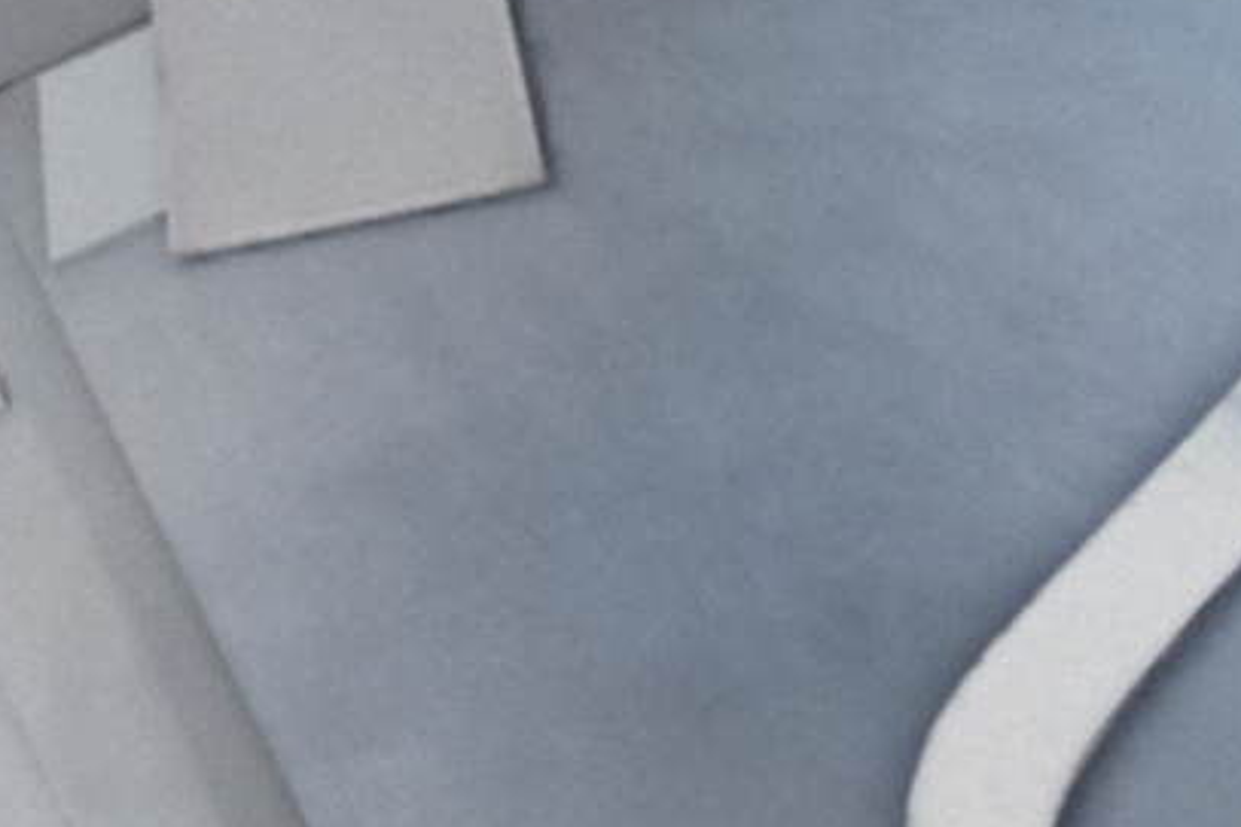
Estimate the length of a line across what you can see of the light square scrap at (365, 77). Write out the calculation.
True size ≈ 19.3 cm
Edges: (158, 123), (514, 44)
Size in the image = √((514 − 158)² + (123 − 44)²) = 365 px
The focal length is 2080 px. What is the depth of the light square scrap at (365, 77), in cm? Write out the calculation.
Depth = focal length × true size / size in the image = 2080 × 19.3 / 365 = 110.0 cm
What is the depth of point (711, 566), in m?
0.888
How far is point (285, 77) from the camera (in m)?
1.097
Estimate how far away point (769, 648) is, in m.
0.860
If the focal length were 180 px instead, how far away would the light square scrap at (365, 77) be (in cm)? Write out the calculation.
Depth = focal length × true size / size in the image = 180 × 19.3 / 365 = 9.5 cm
